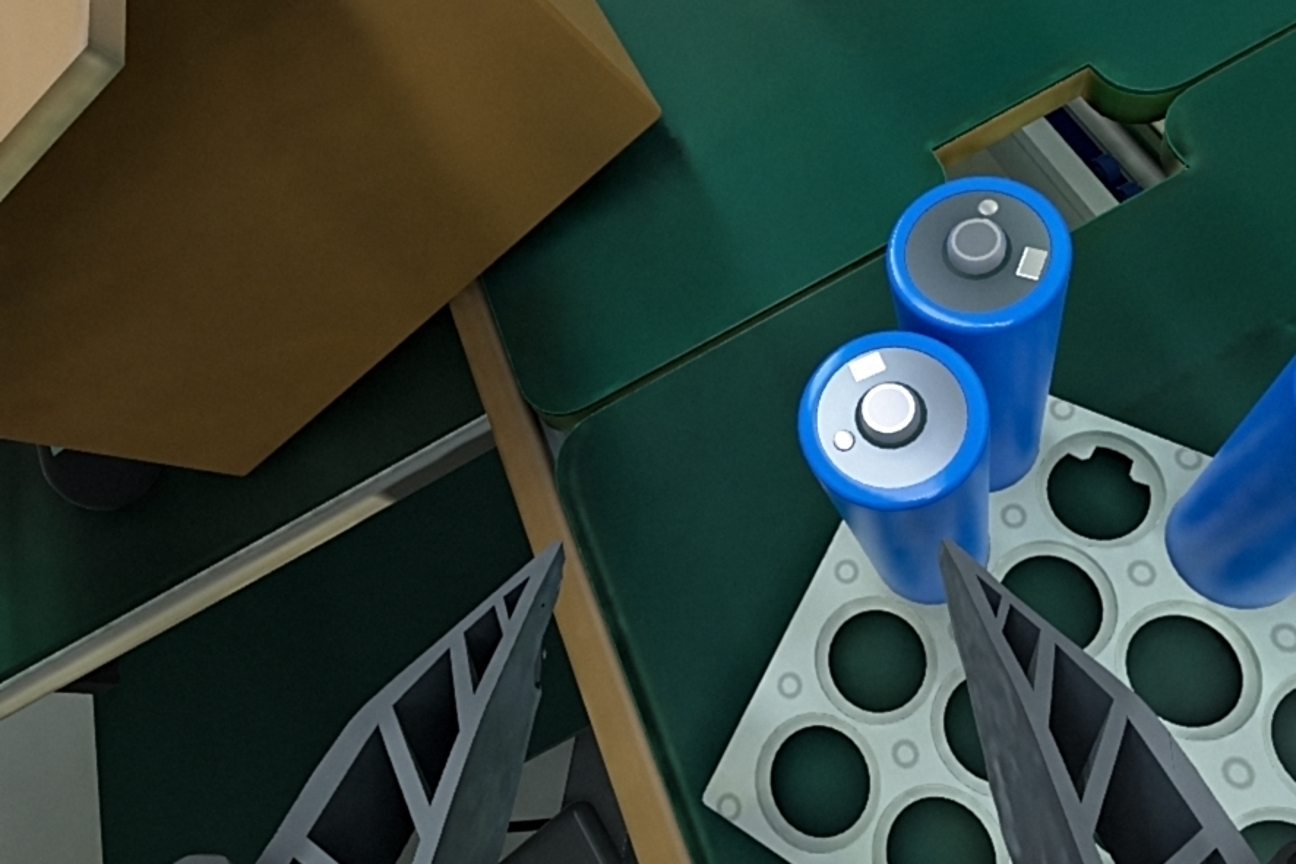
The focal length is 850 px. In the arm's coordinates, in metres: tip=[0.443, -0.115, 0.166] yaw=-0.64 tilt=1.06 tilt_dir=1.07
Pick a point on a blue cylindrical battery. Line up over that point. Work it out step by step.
Blue cylindrical battery: at (909, 481)
Where the gripper would land: (875, 651)
Error right in the image ≈ 0.024 m
Error up in the image ≈ 0.019 m
Image right, in the arm's axes = (cos(yaw), sin(yaw)) = (cos(-0.64), sin(-0.64)) = (0.802, -0.597)
Image up, in the arm's axes = (-sin(yaw), cos(yaw)) = (0.597, 0.802)
Move = error right × image right + error up × image up = 0.024 × (0.802, -0.597) + 0.019 × (0.597, 0.802) = (0.031, 0.001) m
Goal = tip + move = (0.443, -0.115) + (0.031, 0.001) = (0.474, -0.114) m
Length of the move = √(0.031² + 0.001²) = 0.031 m
Lined up before moving (within 0.02 m)? 0.031 ≥ 0.02, so no
